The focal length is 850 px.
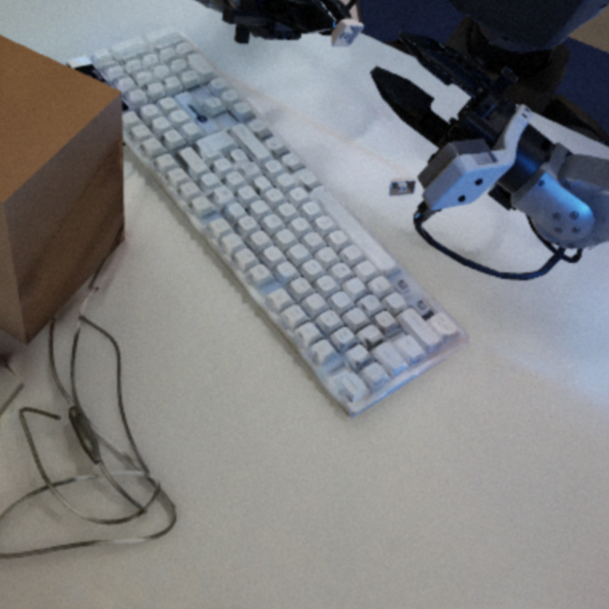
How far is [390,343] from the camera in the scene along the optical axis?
654 mm

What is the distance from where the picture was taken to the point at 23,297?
617mm

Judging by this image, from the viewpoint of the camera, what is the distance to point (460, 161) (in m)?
0.560

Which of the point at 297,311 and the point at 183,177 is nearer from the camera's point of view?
the point at 297,311

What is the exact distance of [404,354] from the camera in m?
0.654

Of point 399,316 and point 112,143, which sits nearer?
point 112,143

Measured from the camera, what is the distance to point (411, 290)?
2.297ft

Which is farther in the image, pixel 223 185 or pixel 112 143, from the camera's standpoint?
pixel 223 185

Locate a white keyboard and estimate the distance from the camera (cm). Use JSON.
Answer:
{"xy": [367, 359], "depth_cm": 64.5}

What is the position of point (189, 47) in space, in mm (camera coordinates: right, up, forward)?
(-113, 253, 830)

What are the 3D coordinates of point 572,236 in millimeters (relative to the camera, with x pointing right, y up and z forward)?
(200, 51, 624)

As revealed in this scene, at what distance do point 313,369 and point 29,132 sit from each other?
0.265 meters

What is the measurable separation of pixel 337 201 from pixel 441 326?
0.486ft

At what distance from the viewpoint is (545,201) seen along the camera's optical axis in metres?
0.614

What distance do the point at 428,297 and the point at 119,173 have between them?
0.268 m

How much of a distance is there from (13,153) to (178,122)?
0.226m

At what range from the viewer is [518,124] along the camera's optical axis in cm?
60.5

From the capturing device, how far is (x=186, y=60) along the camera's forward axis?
0.821 m
